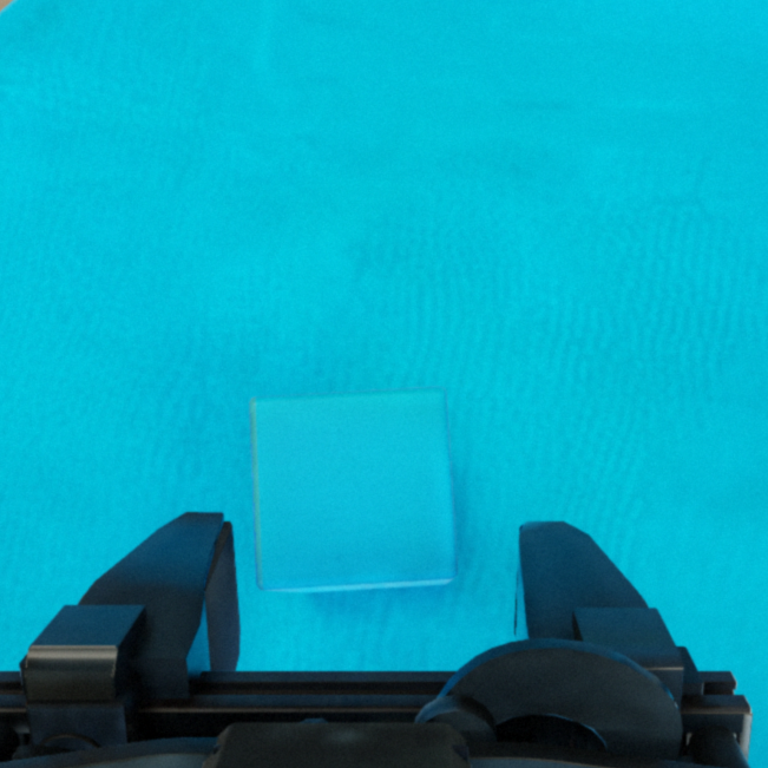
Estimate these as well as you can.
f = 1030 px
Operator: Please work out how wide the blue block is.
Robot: approx. 3.0cm
